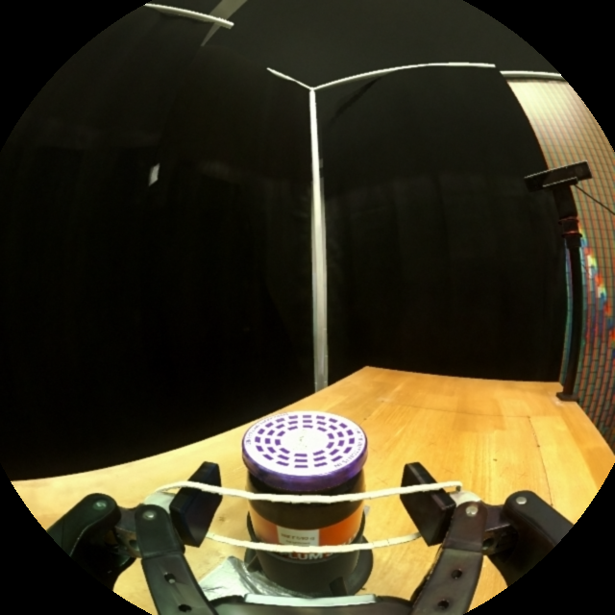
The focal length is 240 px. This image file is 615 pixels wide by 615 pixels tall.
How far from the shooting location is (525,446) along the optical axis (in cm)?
19.4

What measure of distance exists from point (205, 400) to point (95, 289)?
15.56 inches

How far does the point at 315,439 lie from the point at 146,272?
0.559m

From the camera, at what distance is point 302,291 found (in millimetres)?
821

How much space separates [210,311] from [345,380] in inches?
15.52

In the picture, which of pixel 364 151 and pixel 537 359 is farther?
pixel 364 151

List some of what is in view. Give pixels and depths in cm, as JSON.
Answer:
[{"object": "rubber band", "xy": [234, 494], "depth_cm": 5.9}]

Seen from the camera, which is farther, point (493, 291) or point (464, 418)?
point (493, 291)

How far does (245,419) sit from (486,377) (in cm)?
75.4

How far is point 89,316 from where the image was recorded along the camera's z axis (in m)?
0.320

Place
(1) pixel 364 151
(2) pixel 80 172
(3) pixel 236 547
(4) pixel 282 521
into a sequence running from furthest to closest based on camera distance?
(1) pixel 364 151 > (2) pixel 80 172 > (3) pixel 236 547 > (4) pixel 282 521

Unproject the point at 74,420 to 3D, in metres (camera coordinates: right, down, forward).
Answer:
(-0.488, 0.236, 0.282)

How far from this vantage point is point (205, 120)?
51.4 centimetres

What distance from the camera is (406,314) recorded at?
688 mm

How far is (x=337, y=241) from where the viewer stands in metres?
0.899

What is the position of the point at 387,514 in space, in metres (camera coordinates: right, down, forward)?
(0.078, 0.202, 0.160)

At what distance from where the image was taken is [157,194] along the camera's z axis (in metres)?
0.475

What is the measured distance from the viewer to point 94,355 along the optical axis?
1.069ft
